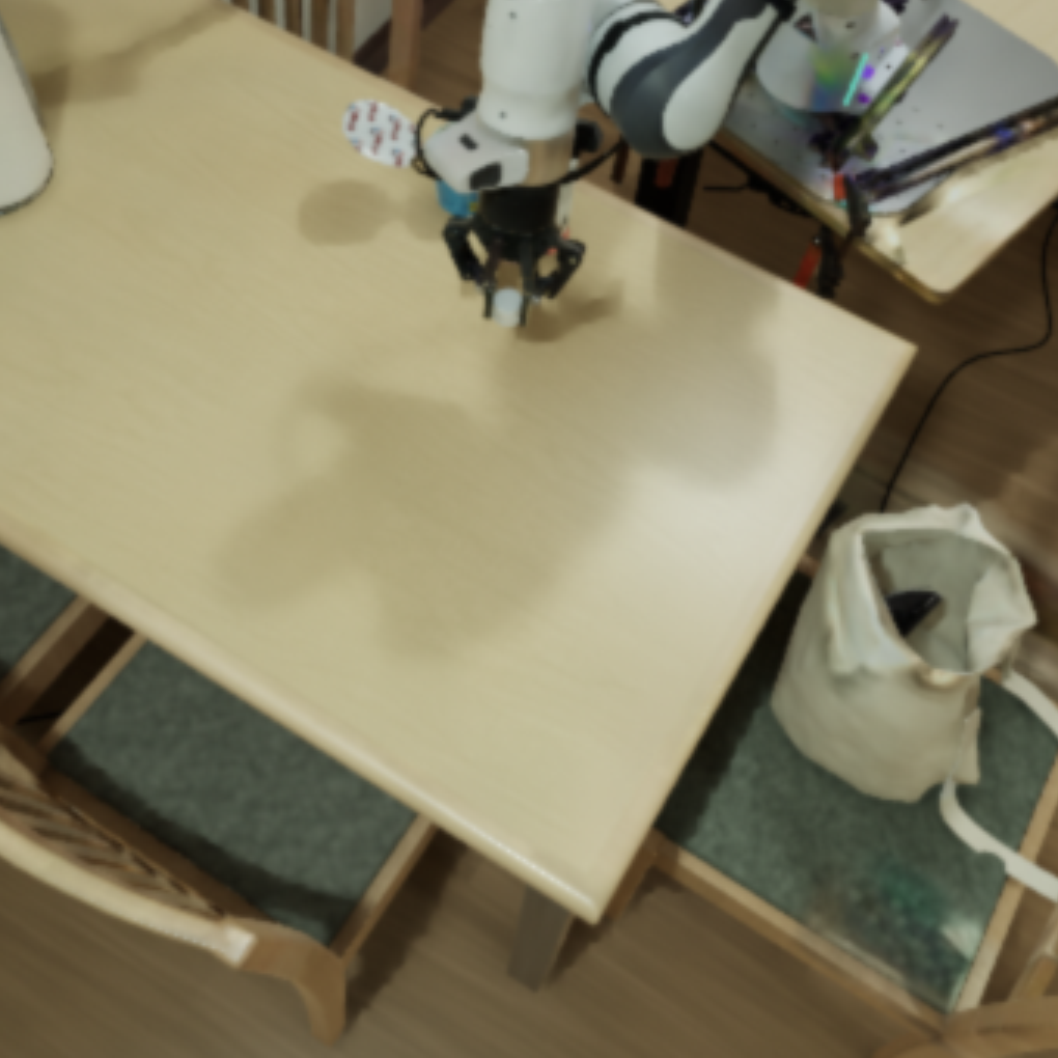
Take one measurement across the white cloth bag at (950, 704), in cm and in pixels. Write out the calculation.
Real span ≈ 30.9 cm
Edges: (897, 799), (1023, 578)
Span in pixels = √((1023 − 897)² + (799 − 578)²) = 254 px
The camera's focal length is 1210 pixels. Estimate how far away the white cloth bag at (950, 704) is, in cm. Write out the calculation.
Depth = focal length × real span ÷ span in pixels = 1210 × 30.9 ÷ 254 = 147.2 cm
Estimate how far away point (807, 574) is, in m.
1.65
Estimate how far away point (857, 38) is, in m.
1.51
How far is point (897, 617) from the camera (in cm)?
136.4
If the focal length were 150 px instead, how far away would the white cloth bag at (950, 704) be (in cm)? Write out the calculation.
Depth = focal length × real span ÷ span in pixels = 150 × 30.9 ÷ 254 = 18.2 cm
